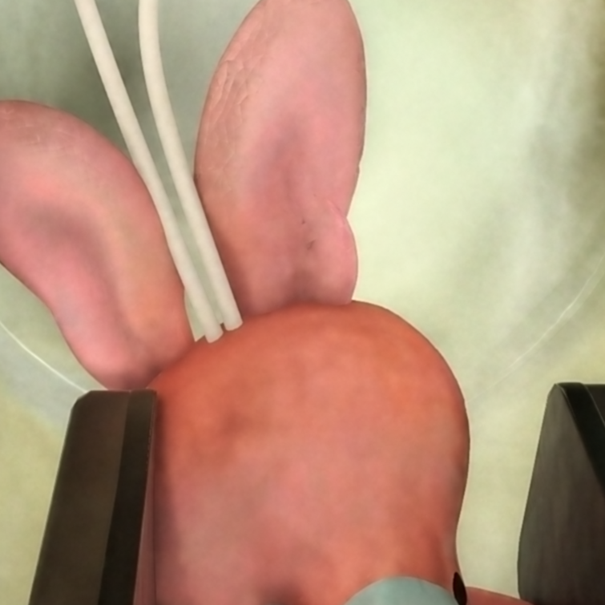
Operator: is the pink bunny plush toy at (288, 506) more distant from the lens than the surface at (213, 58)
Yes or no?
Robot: no
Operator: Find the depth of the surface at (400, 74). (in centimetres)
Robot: 14.1 cm
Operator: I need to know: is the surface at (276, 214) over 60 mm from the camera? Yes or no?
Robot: yes
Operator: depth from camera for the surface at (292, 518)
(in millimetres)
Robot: 72 mm
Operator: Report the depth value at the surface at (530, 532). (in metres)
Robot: 0.086 m
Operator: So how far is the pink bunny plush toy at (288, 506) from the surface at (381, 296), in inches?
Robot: 3.6 in
